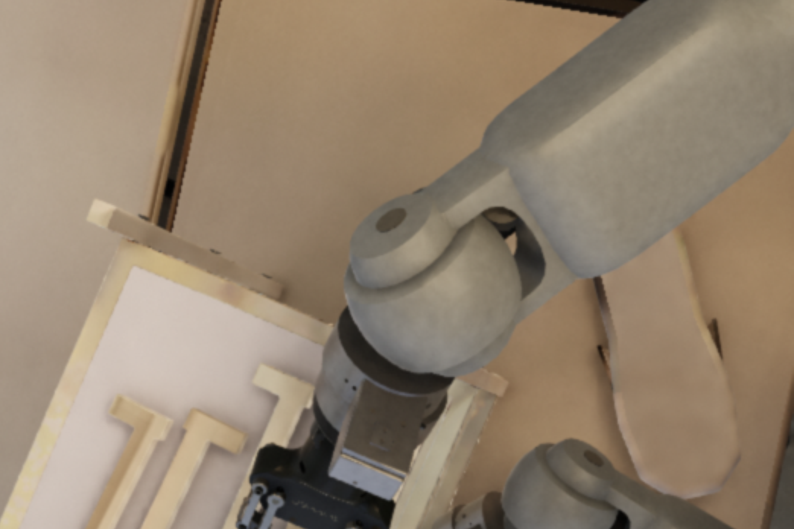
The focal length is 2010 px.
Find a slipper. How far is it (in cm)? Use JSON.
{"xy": [683, 383], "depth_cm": 183.2}
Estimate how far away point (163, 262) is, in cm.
142.1
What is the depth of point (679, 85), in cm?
107.0
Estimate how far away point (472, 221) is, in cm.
109.0
